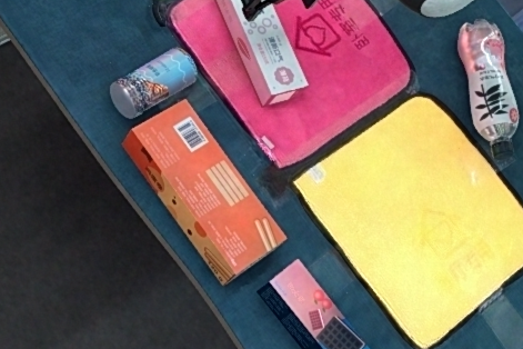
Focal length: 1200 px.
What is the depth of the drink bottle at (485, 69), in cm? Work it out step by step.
True span ≈ 18.9 cm
Endpoints: (475, 20), (501, 140)
Apparent span = sqrt((501 - 475)^2 + (140 - 20)^2) = 123 px
Distance = focal length * true span / apparent span = 1200 * 18.9 / 123 = 184.4 cm
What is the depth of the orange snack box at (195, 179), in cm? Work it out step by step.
True span ≈ 22.6 cm
Endpoints: (151, 117), (255, 263)
Apparent span = sqrt((255 - 151)^2 + (263 - 117)^2) = 179 px
Distance = focal length * true span / apparent span = 1200 * 22.6 / 179 = 151.5 cm
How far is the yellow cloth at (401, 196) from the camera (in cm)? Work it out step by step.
True span ≈ 30.6 cm
Endpoints: (366, 123), (464, 324)
Apparent span = sqrt((464 - 366)^2 + (324 - 123)^2) = 224 px
Distance = focal length * true span / apparent span = 1200 * 30.6 / 224 = 163.9 cm
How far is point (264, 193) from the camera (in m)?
1.592
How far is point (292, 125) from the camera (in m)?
1.650
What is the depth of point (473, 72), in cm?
176.1
